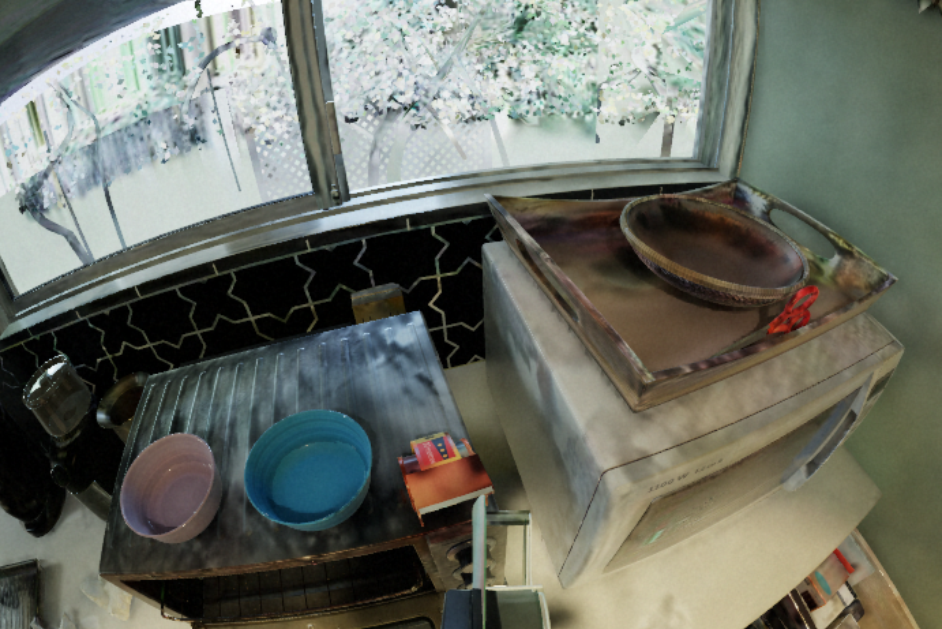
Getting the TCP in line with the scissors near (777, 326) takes 12 inches right and 3 inches up.
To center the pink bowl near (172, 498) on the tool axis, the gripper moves 12 inches left and 4 inches down.
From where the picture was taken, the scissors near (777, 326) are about 14 inches away.
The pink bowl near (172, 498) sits 15 inches from the gripper's fingertips.
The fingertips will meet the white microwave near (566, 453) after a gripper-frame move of 3 inches right, 2 inches down and 11 inches forward.
